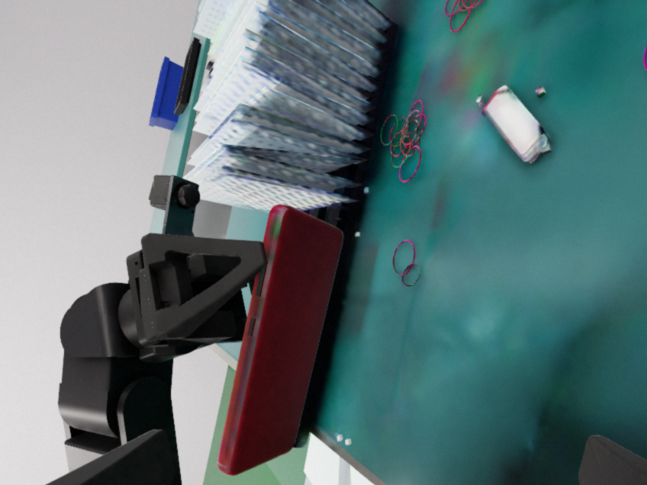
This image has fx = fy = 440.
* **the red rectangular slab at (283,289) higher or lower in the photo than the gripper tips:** Higher
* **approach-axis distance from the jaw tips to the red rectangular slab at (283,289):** 6.7 inches
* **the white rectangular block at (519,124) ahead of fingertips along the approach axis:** 8.5 inches
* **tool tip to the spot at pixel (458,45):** 14.4 inches
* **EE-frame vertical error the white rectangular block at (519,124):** Up by 2.5 inches
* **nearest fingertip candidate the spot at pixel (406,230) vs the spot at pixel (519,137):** The spot at pixel (519,137)
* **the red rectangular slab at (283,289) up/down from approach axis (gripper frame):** Down by 1.2 inches
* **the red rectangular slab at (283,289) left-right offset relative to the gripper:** Left by 2.4 inches
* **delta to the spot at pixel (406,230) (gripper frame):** Right by 0.9 inches; down by 1.0 inches; forward by 11.4 inches
